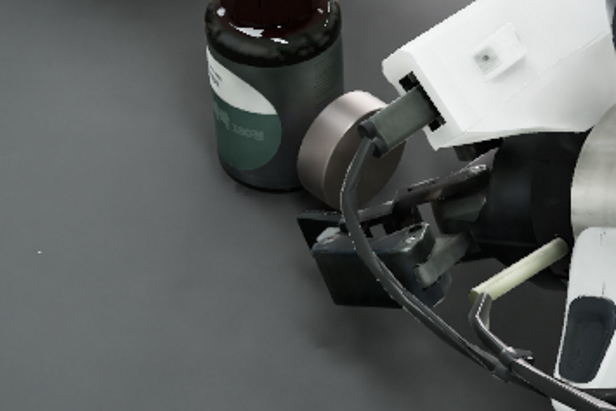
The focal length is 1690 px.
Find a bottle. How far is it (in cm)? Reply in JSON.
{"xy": [287, 42], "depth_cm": 75.9}
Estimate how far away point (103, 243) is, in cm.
79.7
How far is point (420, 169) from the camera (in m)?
0.827
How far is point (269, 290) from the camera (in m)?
0.768
